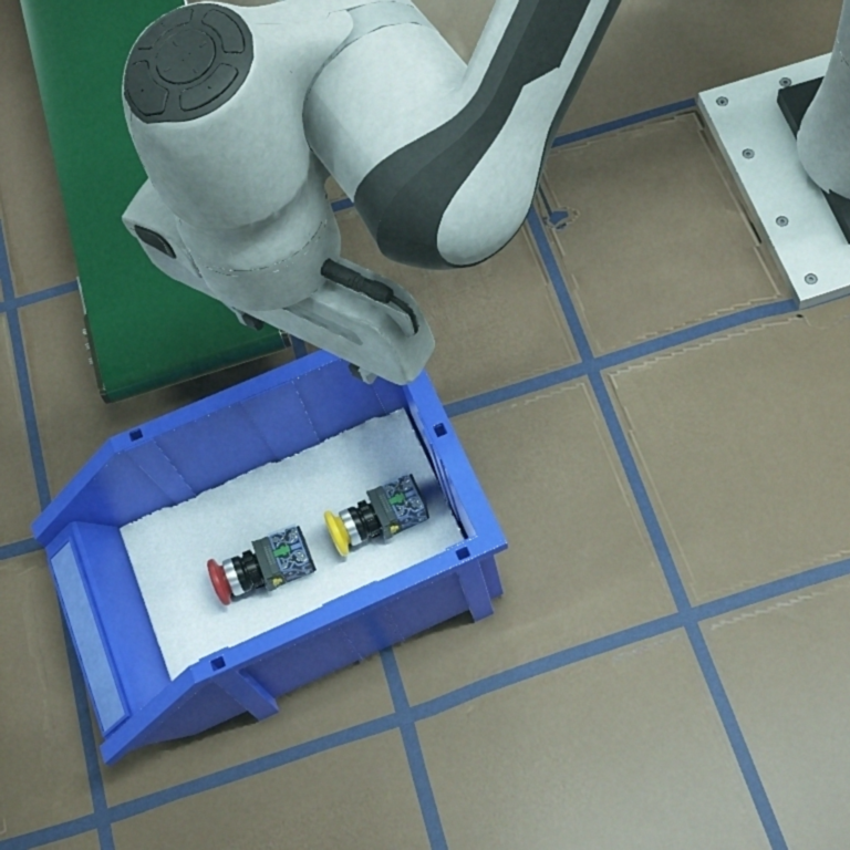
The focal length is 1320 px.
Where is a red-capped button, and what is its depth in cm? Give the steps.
Location: (278, 569)
Edges: (212, 583), (308, 547)
Size in the image = √((308 - 212)² + (583 - 547)²) = 103 px
Physical size ≈ 7.8 cm
Distance = focal length · physical size / size in the image = 1320 · 7.8 / 103 = 100.0 cm
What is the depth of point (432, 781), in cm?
101.4
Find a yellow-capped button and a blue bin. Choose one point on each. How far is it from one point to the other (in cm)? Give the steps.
Yellow-capped button: pixel (394, 510), depth ≈ 104.9 cm
Blue bin: pixel (85, 553), depth ≈ 103.4 cm
Difference across the image ≈ 24.2 cm
Depth difference = 104.9 - 103.4 = 1.5 cm
Total distance = √(difference across the image² + depth difference²) = √(24.2² + 1.5²) = 24.2 cm
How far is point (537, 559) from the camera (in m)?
1.087
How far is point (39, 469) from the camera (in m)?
1.138
